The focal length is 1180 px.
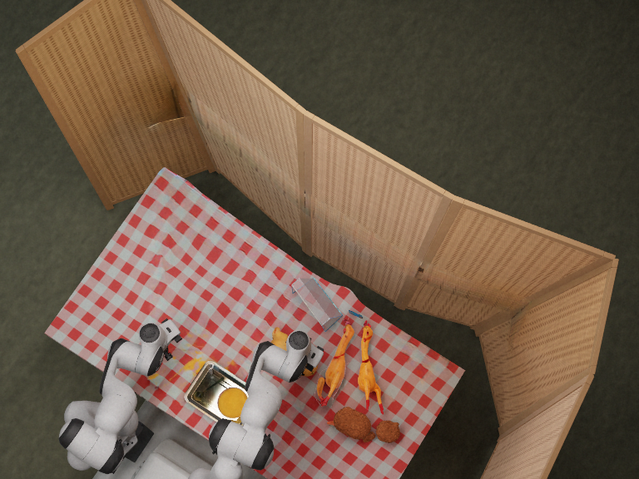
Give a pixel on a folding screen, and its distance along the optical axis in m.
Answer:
(344, 195), 4.245 m

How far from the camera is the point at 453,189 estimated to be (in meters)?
5.447

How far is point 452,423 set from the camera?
515.8cm

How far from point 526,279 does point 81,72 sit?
5.688 ft

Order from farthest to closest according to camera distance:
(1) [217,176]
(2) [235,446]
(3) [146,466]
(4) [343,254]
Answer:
(1) [217,176]
(4) [343,254]
(3) [146,466]
(2) [235,446]

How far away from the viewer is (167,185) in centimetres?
468.7

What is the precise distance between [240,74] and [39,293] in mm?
1916

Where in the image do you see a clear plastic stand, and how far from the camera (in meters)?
(313, 290), 4.487 meters

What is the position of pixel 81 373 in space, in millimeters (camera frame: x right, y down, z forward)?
(-1052, 595, 5206)

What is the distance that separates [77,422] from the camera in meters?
3.745

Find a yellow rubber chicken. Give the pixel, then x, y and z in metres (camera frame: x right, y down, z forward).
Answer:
[351, 335], at (0.123, 0.368, 4.496)

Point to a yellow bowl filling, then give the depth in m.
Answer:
(228, 393), 4.416 m

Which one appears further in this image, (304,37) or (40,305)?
(304,37)

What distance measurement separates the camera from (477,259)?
13.554 ft

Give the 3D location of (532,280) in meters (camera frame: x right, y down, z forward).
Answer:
(0.750, 0.145, 4.132)

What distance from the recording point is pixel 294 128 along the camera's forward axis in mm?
3911

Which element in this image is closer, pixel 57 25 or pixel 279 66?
pixel 57 25

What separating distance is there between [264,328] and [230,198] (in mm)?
1060

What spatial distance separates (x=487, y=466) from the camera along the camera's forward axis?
5.028 meters

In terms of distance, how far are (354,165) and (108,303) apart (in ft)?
4.099

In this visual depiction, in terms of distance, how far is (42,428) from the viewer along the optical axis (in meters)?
5.140
